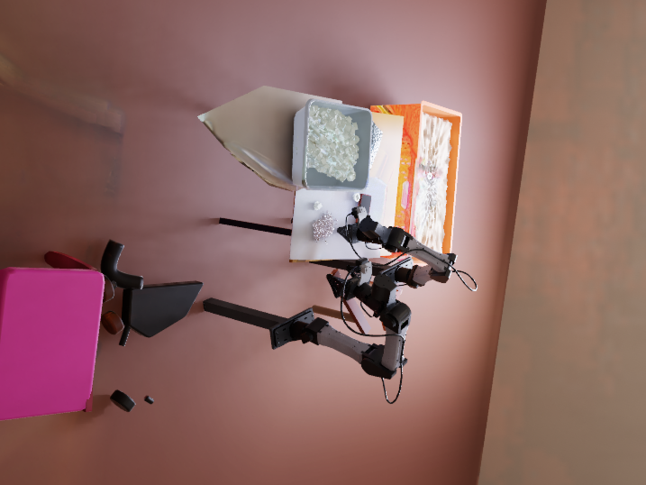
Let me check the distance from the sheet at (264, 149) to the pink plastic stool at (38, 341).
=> 3.2 feet
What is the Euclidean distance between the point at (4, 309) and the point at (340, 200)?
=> 4.4 feet
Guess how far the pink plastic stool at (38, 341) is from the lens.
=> 6.9 feet
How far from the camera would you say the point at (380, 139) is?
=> 10.2 feet
